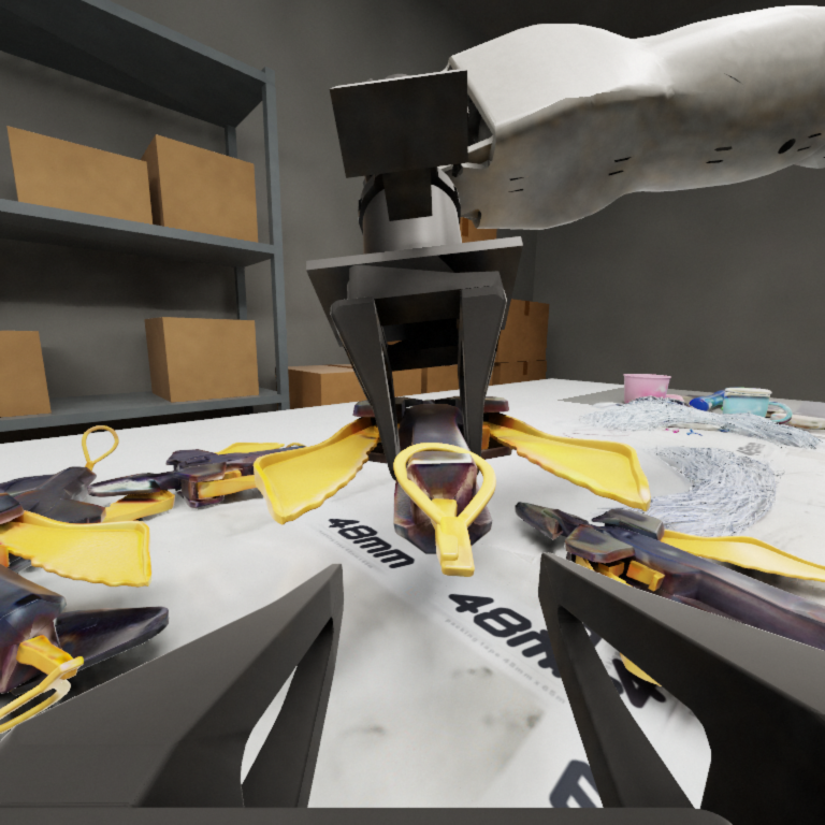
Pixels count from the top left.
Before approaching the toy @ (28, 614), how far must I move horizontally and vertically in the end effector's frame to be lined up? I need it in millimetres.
Left by 160 mm, then down by 42 mm.
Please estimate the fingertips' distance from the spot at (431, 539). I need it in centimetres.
1.7 cm.
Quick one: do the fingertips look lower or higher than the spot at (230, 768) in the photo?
Higher.
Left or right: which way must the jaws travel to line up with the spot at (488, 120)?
Right.
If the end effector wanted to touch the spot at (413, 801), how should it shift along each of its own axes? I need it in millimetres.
Left by 8 mm, then down by 104 mm, then forward by 11 mm.
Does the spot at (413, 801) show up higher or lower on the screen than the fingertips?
Lower.
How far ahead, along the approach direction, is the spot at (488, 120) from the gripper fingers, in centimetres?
16.6 cm.
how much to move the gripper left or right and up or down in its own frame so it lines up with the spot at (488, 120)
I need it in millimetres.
Right by 36 mm, then up by 183 mm.
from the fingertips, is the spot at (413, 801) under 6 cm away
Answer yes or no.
No.
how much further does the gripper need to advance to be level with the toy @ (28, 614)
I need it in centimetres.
3.5 cm.
